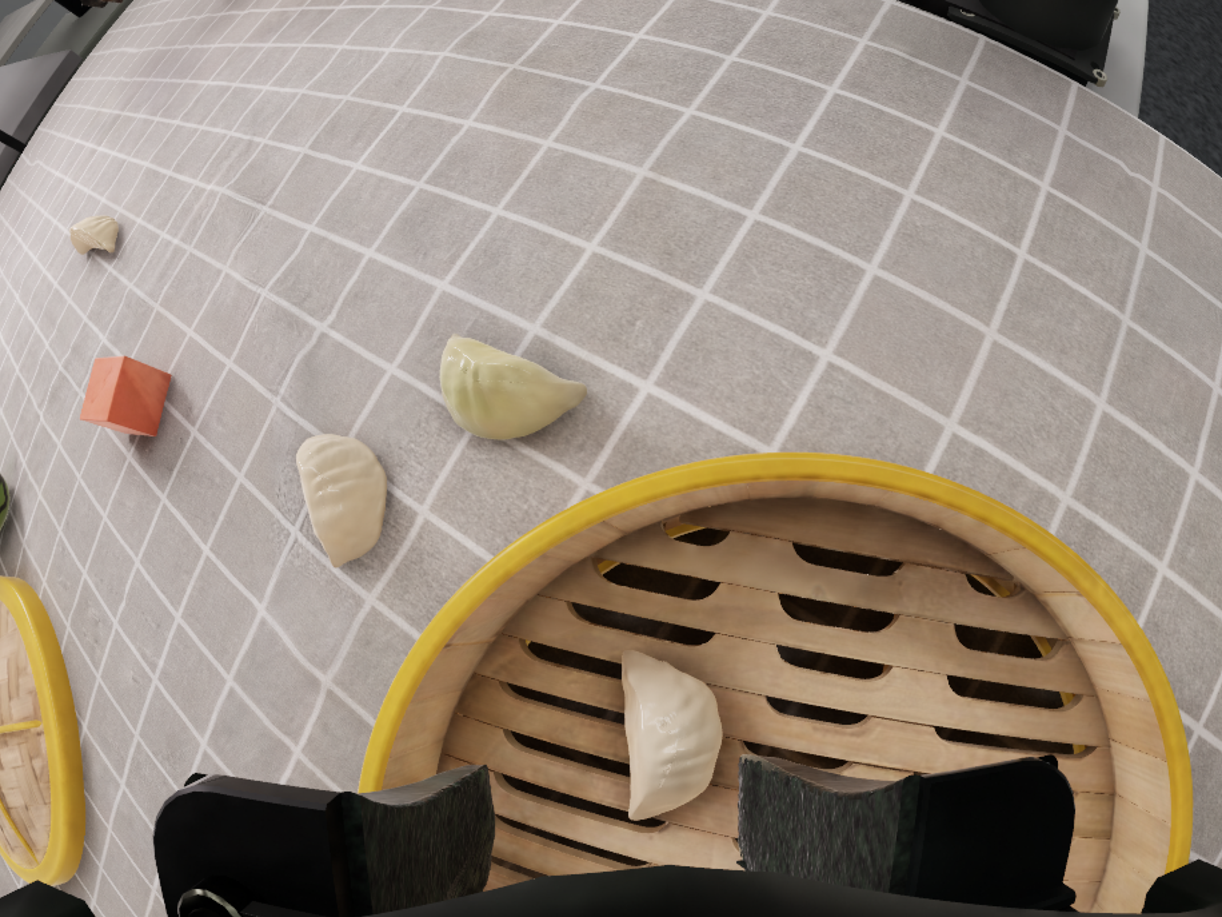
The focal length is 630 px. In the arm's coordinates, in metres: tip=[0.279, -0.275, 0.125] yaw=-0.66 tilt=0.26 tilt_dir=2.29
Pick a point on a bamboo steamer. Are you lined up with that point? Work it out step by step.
Bamboo steamer: at (1023, 566)
Where the gripper would land: (643, 784)
Offset right in the image ~ 0.098 m
Offset up in the image ~ 0.050 m
Image right, in the arm's axes = (cos(yaw), sin(yaw)) = (cos(-0.66), sin(-0.66)) = (0.790, -0.613)
Image up, in the arm's axes = (-sin(yaw), cos(yaw)) = (0.613, 0.790)
Move = offset right * image right + offset up * image up = 0.098 * (0.790, -0.613) + 0.050 * (0.613, 0.790) = (0.108, -0.021) m
Goal = tip + move = (0.279, -0.275) + (0.108, -0.021) = (0.387, -0.296) m
Length of the move = sqrt(0.108**2 + (-0.021)**2) = 0.110 m
Lined up (within 0.02 m)? 0.110 >= 0.02, so no
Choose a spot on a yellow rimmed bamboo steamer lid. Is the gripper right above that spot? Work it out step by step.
Yellow rimmed bamboo steamer lid: at (28, 688)
Where the gripper would land: (643, 784)
Offset right in the image ~ -0.376 m
Offset up in the image ~ -0.022 m (measured in the arm's xy plane; from this camera angle, the point appears above the landing spot)
Image right, in the arm's axes = (cos(yaw), sin(yaw)) = (cos(-0.66), sin(-0.66)) = (0.790, -0.613)
Image up, in the arm's axes = (-sin(yaw), cos(yaw)) = (0.613, 0.790)
Move = offset right * image right + offset up * image up = -0.376 * (0.790, -0.613) + (-0.022) * (0.613, 0.790) = (-0.311, 0.213) m
Goal = tip + move = (0.279, -0.275) + (-0.311, 0.213) = (-0.032, -0.062) m
Length of the move = sqrt((-0.311)**2 + 0.213**2) = 0.377 m
Lined up (within 0.02 m)? 0.377 >= 0.02, so no
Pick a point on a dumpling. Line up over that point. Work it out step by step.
Dumpling: at (344, 462)
Where the gripper would land: (643, 784)
Offset right in the image ~ -0.118 m
Offset up in the image ~ 0.095 m
Image right, in the arm's axes = (cos(yaw), sin(yaw)) = (cos(-0.66), sin(-0.66)) = (0.790, -0.613)
Image up, in the arm's axes = (-sin(yaw), cos(yaw)) = (0.613, 0.790)
Move = offset right * image right + offset up * image up = -0.118 * (0.790, -0.613) + 0.095 * (0.613, 0.790) = (-0.035, 0.147) m
Goal = tip + move = (0.279, -0.275) + (-0.035, 0.147) = (0.244, -0.128) m
Length of the move = sqrt((-0.035)**2 + 0.147**2) = 0.151 m
Lined up to begin with (within 0.02 m)? 0.151 >= 0.02, so no
